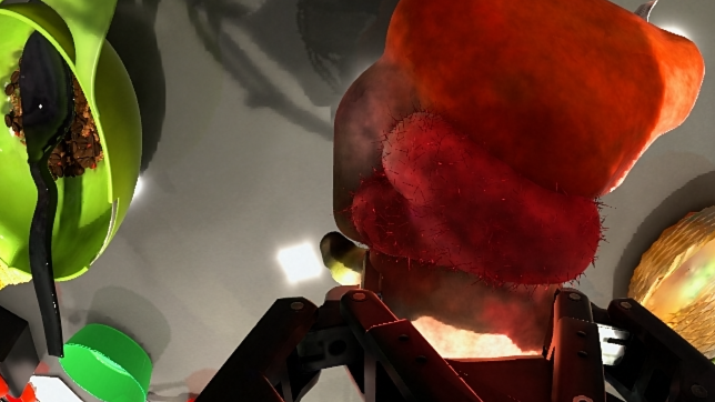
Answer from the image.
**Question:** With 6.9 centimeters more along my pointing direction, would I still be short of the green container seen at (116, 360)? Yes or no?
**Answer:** yes

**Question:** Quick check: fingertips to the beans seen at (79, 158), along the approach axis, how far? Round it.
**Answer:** About 9 centimeters, forward only.

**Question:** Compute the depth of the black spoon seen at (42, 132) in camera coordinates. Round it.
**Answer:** 20 centimeters, roughly.

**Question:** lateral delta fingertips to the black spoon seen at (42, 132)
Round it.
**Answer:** Approximately 27 centimeters left.

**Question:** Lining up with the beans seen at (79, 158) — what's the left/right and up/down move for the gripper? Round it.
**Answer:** Shift 26 centimeters left and 5 centimeters up.

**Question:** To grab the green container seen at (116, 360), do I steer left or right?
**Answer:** Left, I think.

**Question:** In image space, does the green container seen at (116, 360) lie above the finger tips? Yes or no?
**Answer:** No.

